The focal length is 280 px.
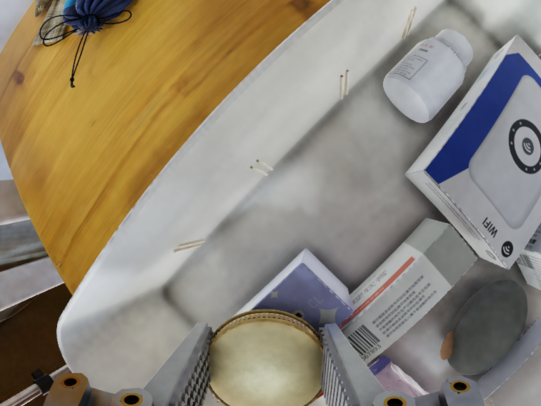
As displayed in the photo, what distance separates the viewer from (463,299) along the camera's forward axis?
141mm

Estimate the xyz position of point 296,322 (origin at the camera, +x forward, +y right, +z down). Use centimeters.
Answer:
(10.7, 1.0, 4.8)

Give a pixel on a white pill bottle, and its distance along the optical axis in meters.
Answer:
(415, 94), 0.114 meters

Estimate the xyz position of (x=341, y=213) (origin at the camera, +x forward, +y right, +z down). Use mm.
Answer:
(154, 39, 6)

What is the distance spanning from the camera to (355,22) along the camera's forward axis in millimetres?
83

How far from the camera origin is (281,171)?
15.9 cm

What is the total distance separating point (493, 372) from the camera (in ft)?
0.371

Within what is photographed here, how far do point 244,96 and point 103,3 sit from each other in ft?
0.614

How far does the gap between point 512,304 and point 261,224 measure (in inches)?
6.13

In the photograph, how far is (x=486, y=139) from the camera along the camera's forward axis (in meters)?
0.106

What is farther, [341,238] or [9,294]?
[9,294]

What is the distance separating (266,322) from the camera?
0.333ft

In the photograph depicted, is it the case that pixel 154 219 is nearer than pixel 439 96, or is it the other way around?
pixel 154 219

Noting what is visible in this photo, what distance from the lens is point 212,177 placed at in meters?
0.103

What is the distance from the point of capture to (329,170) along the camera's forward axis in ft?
0.505

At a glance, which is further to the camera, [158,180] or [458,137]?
[458,137]

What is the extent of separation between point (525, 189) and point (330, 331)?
12.2 cm

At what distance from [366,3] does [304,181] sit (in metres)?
0.099

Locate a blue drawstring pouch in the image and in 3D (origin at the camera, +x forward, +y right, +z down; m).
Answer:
(104, 10), at (0.158, -0.130, -0.151)
